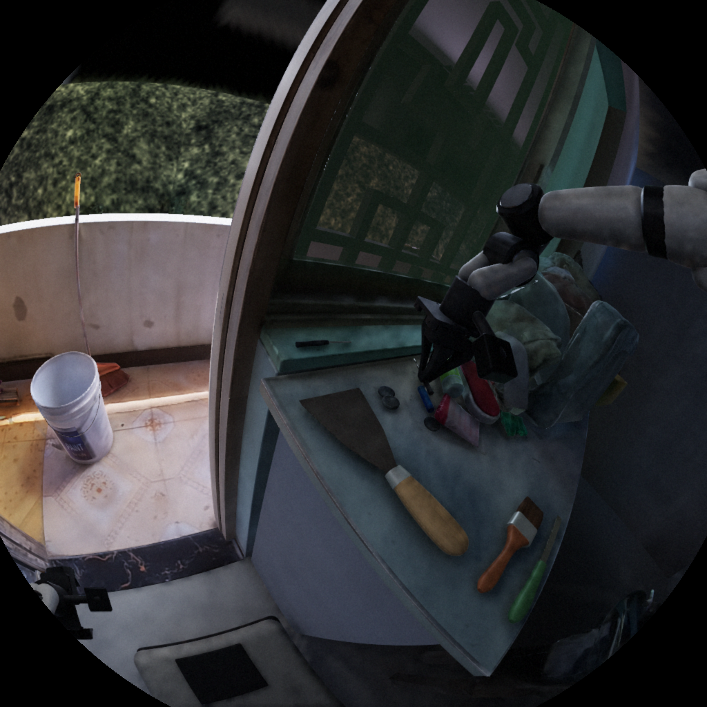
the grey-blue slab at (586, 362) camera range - 34.1 centimetres
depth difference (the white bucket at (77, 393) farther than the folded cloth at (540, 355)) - 36.0 centimetres
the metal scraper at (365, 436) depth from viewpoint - 24.6 centimetres
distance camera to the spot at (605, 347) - 30.0 centimetres
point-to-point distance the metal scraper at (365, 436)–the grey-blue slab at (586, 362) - 39.3 centimetres
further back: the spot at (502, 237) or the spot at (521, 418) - the spot at (521, 418)
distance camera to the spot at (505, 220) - 25.4 centimetres
